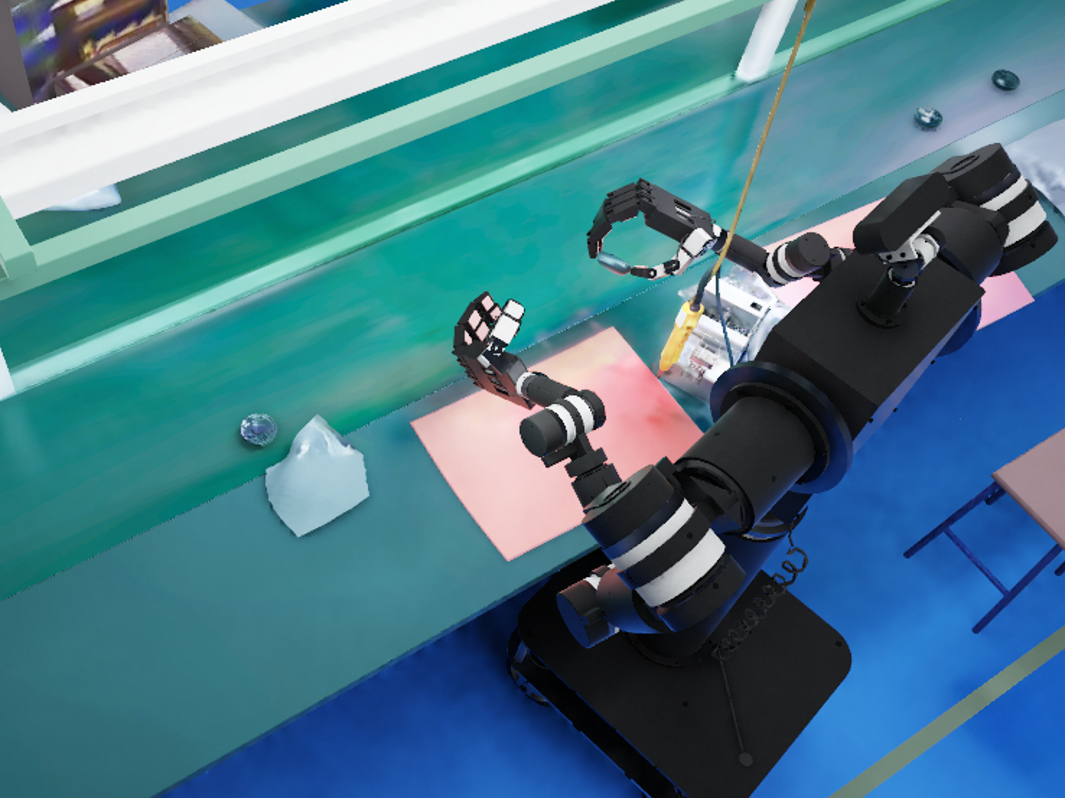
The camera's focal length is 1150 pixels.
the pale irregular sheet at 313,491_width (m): 0.21
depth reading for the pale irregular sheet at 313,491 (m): 2.15
